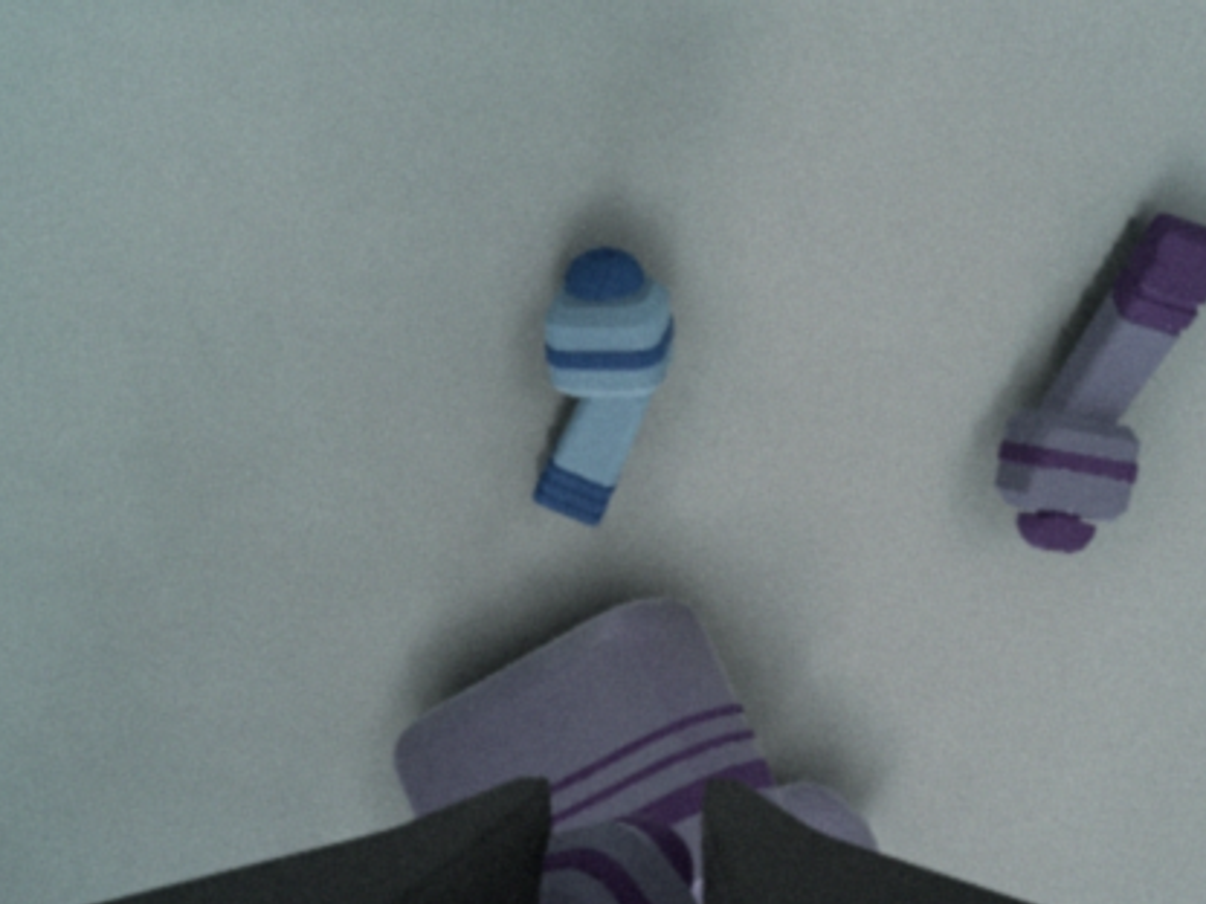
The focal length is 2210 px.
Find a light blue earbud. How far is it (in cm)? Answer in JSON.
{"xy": [613, 372], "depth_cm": 24.9}
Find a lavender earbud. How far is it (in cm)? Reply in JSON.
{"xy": [1079, 430], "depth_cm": 24.5}
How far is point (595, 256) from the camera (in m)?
0.250
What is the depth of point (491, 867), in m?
0.143
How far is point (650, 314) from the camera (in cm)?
24.7
